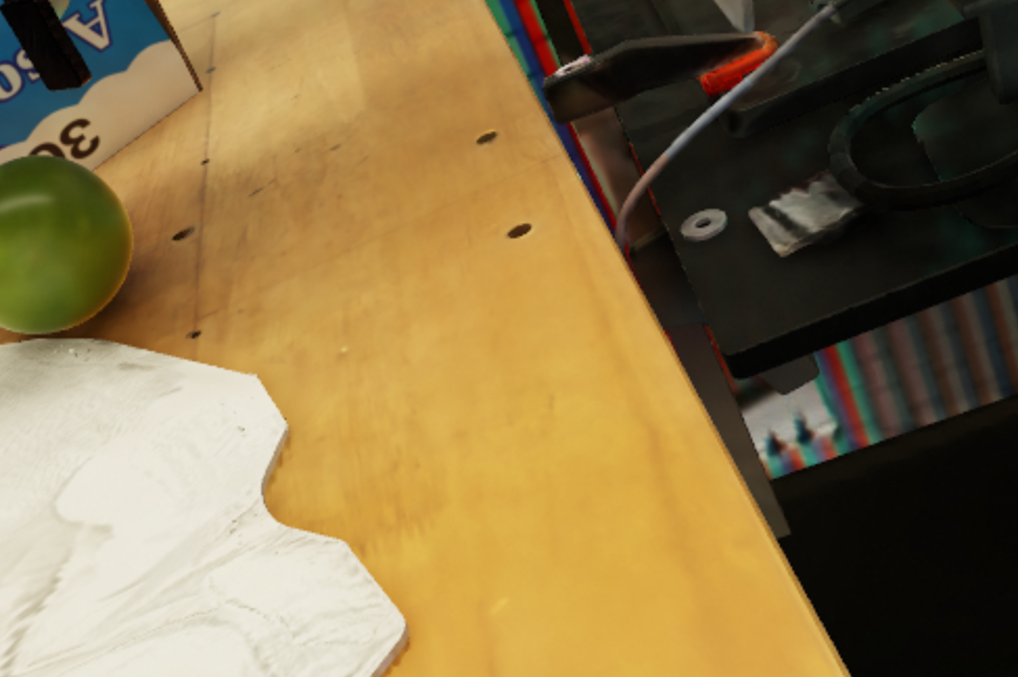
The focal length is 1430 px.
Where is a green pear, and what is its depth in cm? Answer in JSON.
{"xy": [5, 243], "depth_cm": 49.9}
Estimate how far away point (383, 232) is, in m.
0.500
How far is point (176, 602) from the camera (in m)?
0.357
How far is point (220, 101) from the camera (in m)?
0.698
